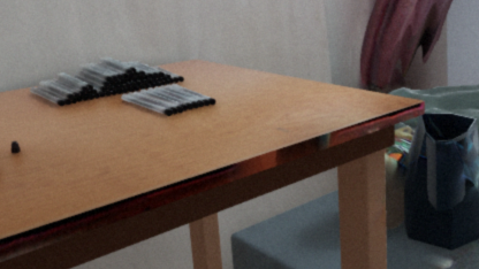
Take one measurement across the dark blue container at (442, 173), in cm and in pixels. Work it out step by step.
Real size ≈ 28.9 cm
Opposite edges: (441, 247), (453, 114)
Size in the image = √((453 − 441)² + (247 − 114)²) = 134 px
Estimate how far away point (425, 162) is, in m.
1.154
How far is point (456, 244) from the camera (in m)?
1.196
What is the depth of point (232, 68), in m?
1.081
